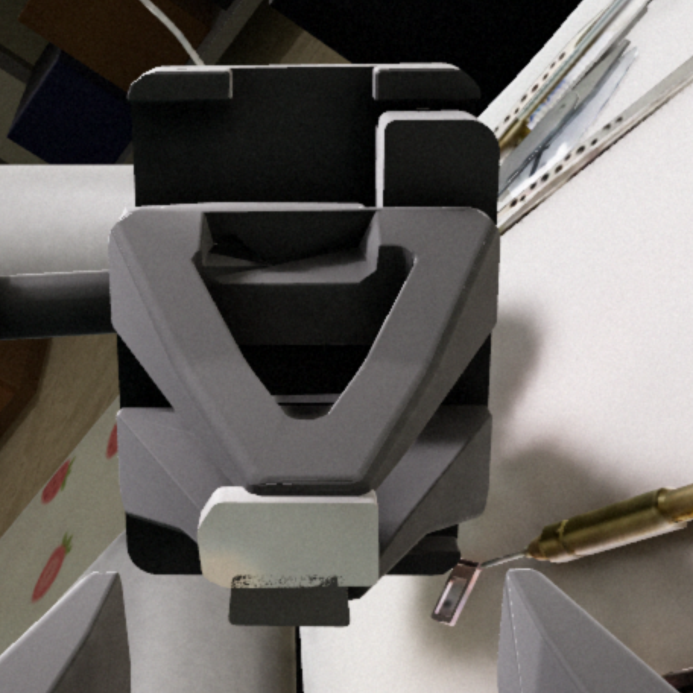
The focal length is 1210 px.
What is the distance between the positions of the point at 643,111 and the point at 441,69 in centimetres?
22.5

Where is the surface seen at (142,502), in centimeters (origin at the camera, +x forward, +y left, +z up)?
(20.4, 3.5, -2.7)

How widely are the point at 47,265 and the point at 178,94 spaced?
21.0 cm

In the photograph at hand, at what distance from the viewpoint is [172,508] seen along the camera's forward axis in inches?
7.28

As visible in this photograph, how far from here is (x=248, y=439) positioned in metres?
0.155

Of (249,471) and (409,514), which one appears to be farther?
(409,514)

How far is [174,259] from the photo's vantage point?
0.195 m

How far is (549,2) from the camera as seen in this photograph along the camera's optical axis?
0.620 meters

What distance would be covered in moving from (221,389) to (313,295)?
0.039 m

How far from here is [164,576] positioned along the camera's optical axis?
0.468 m

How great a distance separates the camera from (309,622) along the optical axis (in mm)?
150

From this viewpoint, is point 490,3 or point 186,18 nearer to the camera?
point 490,3

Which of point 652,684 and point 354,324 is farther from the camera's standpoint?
point 354,324

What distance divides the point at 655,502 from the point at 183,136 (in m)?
0.155

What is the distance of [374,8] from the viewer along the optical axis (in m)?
0.614

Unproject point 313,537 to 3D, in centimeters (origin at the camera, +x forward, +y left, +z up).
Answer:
(14.7, 0.4, -2.3)

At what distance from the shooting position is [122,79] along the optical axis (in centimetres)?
190.7

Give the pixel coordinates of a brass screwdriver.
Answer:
(643,512)
